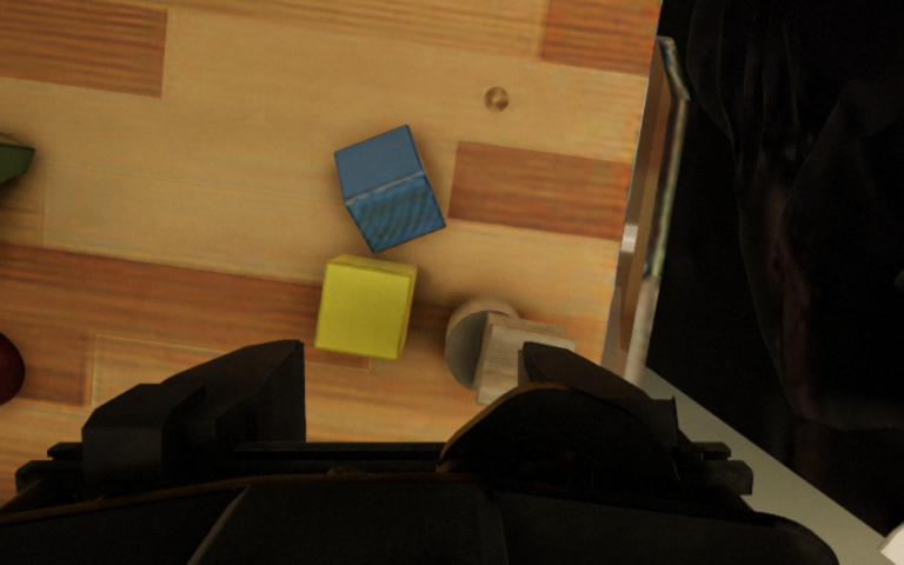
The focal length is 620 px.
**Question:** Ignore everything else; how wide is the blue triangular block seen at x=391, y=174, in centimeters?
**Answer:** 2.9 centimeters.

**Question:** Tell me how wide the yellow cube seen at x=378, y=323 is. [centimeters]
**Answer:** 3.0 centimeters.

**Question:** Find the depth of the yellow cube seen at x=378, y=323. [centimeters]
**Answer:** 20.4 centimeters.

